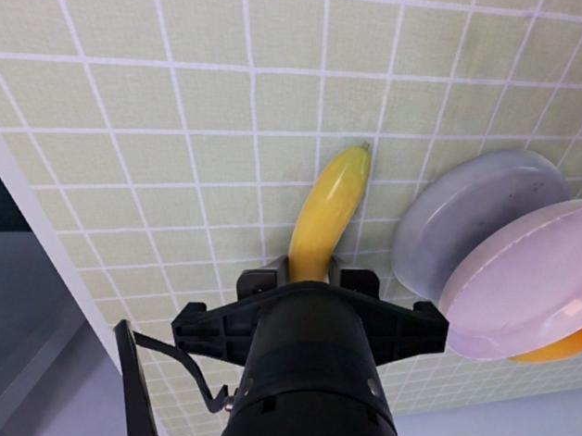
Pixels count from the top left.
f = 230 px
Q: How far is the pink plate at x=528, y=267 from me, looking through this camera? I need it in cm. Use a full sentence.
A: The pink plate at x=528, y=267 has a depth from the camera of 18.5 centimeters.
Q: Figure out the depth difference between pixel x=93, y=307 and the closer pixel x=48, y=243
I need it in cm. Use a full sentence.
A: The depth of pixel x=93, y=307 minus the depth of pixel x=48, y=243 comes out to 3.9 centimeters.
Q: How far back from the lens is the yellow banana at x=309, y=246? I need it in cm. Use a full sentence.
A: The estimated depth of the yellow banana at x=309, y=246 from the camera is 17.2 centimeters.
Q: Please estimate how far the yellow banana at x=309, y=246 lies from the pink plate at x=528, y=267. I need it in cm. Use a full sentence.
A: The yellow banana at x=309, y=246 and the pink plate at x=528, y=267 sit about 19.7 centimeters from each other.
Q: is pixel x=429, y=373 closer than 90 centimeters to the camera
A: Yes.
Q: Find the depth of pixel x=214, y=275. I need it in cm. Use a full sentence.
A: From where the picture was taken, pixel x=214, y=275 is about 23.8 centimeters away.
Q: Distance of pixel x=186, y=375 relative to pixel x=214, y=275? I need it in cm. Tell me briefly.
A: As the crow flies, pixel x=214, y=275 to pixel x=186, y=375 is 18.9 centimeters.
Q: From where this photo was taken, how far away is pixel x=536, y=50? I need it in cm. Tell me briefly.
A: The picture puts pixel x=536, y=50 at a depth of 15.6 centimeters.
